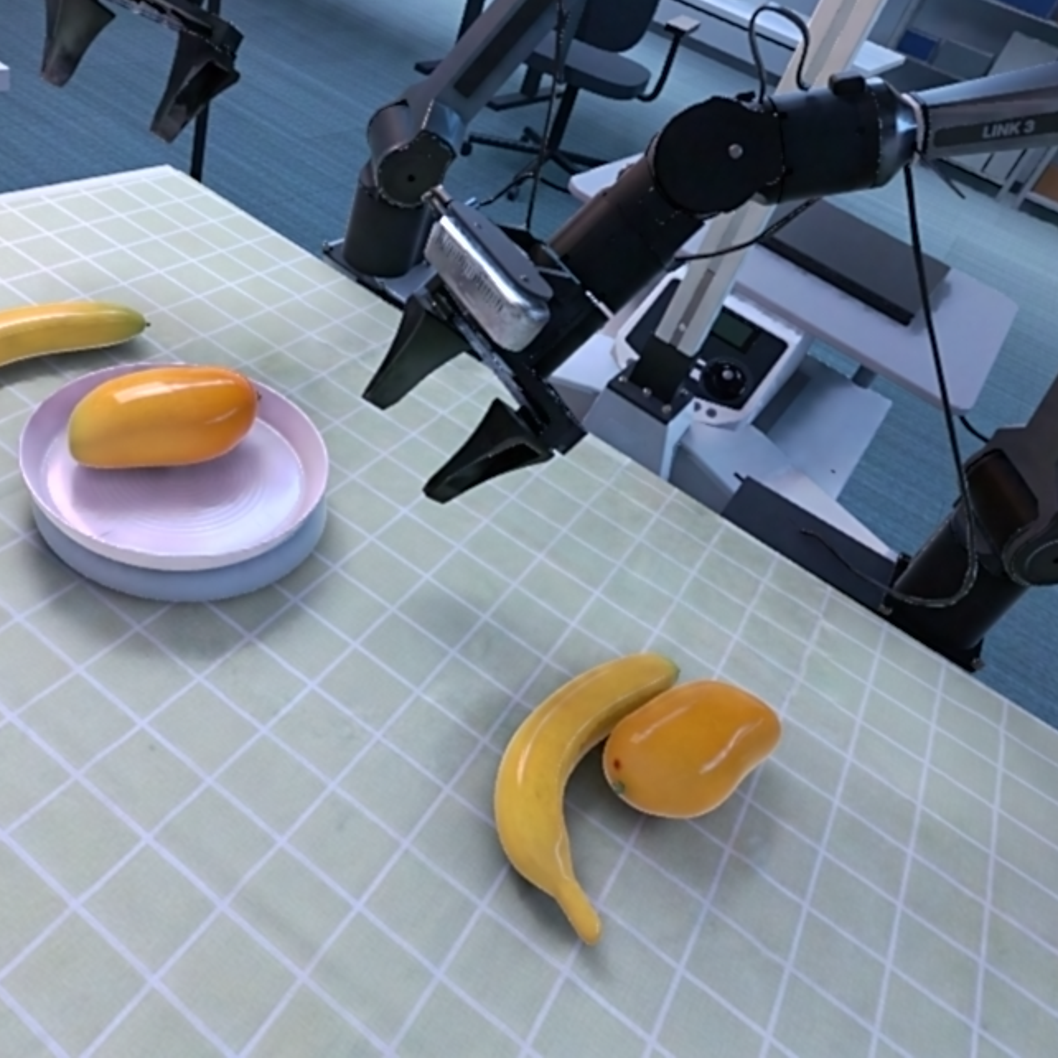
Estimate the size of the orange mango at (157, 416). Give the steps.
Actual span ≈ 11.1 cm
Opposite edges: (69, 421), (256, 412)
Span in the image = √((256 - 69)² + (421 - 412)²) = 187 px
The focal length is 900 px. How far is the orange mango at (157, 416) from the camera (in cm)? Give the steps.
Depth = focal length × actual span / span in the image = 900 × 11.1 / 187 = 53.4 cm
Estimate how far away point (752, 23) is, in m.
0.451
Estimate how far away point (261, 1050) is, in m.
0.366
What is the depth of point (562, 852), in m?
0.442
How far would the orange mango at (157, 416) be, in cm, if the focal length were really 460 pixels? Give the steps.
Depth = focal length × actual span / span in the image = 460 × 11.1 / 187 = 27.3 cm
